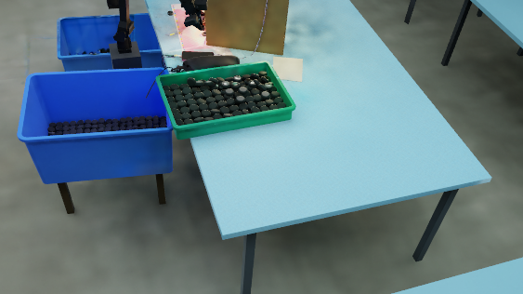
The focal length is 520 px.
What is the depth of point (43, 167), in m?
2.294
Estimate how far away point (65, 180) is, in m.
2.387
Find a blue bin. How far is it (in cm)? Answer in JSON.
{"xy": [80, 166], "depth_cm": 234.0}
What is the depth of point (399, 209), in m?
2.979
